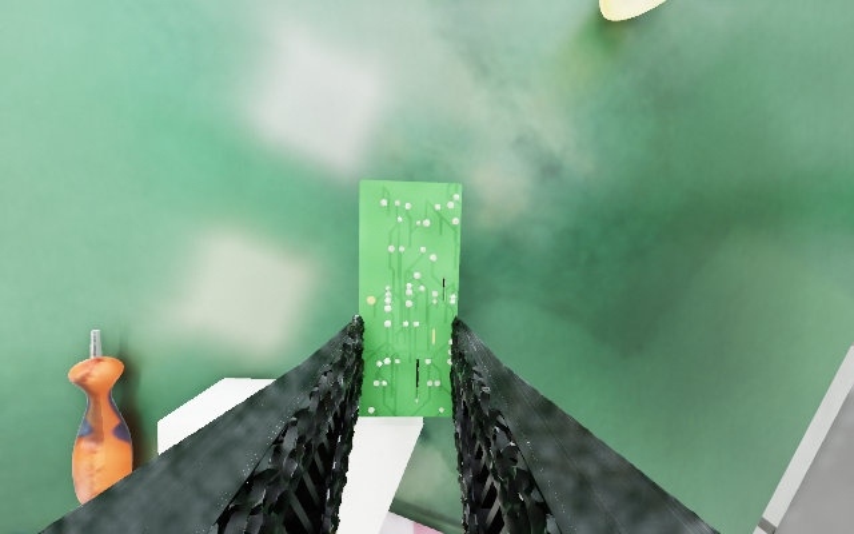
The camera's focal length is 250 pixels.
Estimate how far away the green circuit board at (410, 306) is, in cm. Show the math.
True size ≈ 8.6 cm
Edge pixels: (410, 181), (410, 416)
Size in pixels = 416 − 181 = 235 px
Depth = focal length × true size / size in pixels = 250 × 8.6 / 235 = 9.1 cm
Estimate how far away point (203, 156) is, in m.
0.150
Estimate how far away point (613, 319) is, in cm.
17.1
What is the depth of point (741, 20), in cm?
16.1
